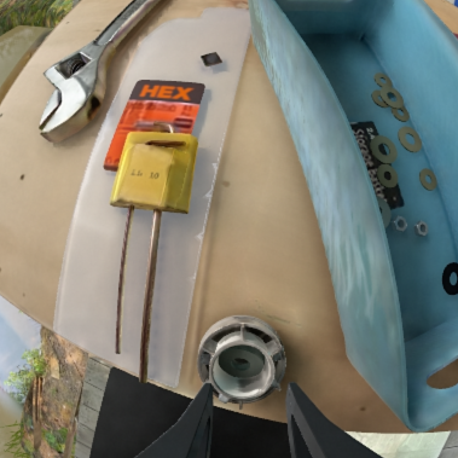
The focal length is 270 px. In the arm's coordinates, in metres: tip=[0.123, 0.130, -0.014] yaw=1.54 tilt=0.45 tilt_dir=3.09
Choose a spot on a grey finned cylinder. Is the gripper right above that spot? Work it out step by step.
Grey finned cylinder: at (235, 324)
Where the gripper would land: (247, 370)
Gap right in the picture: about -0.007 m
Gap up in the picture: about 0.029 m
Picture right, in the arm's axes = (cos(yaw), sin(yaw)) = (cos(1.54), sin(1.54)) = (0.031, 1.000)
Picture up, in the arm's axes = (-sin(yaw), cos(yaw)) = (-1.000, 0.031)
Move = gap right * picture right + gap up * picture up = -0.007 * (0.031, 1.000) + 0.029 * (-1.000, 0.031) = (-0.029, -0.006) m
Target = tip + move = (0.123, 0.130) + (-0.029, -0.006) = (0.094, 0.124) m
Length of the move = sqrt((-0.029)^2 + (-0.006)^2) = 0.030 m
Lined up (within 0.02 m)? 0.030 >= 0.02, so no
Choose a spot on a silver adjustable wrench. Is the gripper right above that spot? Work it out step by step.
Silver adjustable wrench: at (68, 106)
Where the gripper would land: (247, 370)
Gap right in the picture: about -0.133 m
Gap up in the picture: about 0.172 m
Picture right, in the arm's axes = (cos(yaw), sin(yaw)) = (cos(1.54), sin(1.54)) = (0.031, 1.000)
Picture up, in the arm's axes = (-sin(yaw), cos(yaw)) = (-1.000, 0.031)
Move = gap right * picture right + gap up * picture up = -0.133 * (0.031, 1.000) + 0.172 * (-1.000, 0.031) = (-0.176, -0.128) m
Target = tip + move = (0.123, 0.130) + (-0.176, -0.128) = (-0.053, 0.002) m
Length of the move = sqrt((-0.176)^2 + (-0.128)^2) = 0.218 m
Lined up (within 0.02 m)? 0.218 >= 0.02, so no
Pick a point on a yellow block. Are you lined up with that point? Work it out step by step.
Yellow block: at (155, 167)
Where the gripper would land: (247, 370)
Gap right in the picture: about -0.053 m
Gap up in the picture: about 0.115 m
Picture right, in the arm's axes = (cos(yaw), sin(yaw)) = (cos(1.54), sin(1.54)) = (0.031, 1.000)
Picture up, in the arm's axes = (-sin(yaw), cos(yaw)) = (-1.000, 0.031)
Move = gap right * picture right + gap up * picture up = -0.053 * (0.031, 1.000) + 0.115 * (-1.000, 0.031) = (-0.117, -0.049) m
Target = tip + move = (0.123, 0.130) + (-0.117, -0.049) = (0.006, 0.081) m
Length of the move = sqrt((-0.117)^2 + (-0.049)^2) = 0.127 m
Lined up (within 0.02 m)? 0.127 >= 0.02, so no
